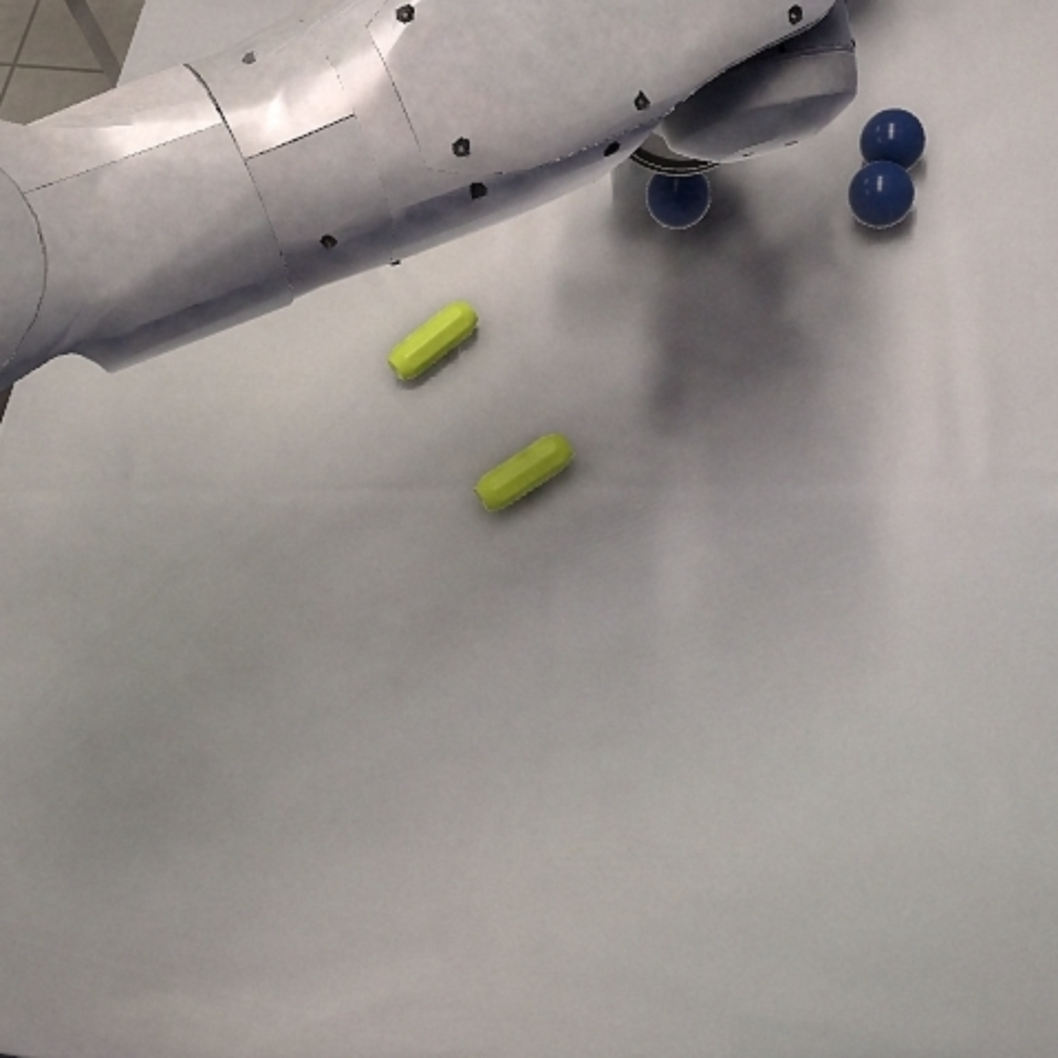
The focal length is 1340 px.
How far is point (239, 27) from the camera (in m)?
0.81
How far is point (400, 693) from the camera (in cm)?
64.2
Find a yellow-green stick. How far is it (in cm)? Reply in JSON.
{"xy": [543, 463], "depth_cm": 66.6}
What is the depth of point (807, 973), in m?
0.58
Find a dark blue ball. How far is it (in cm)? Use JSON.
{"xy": [889, 133], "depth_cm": 70.9}
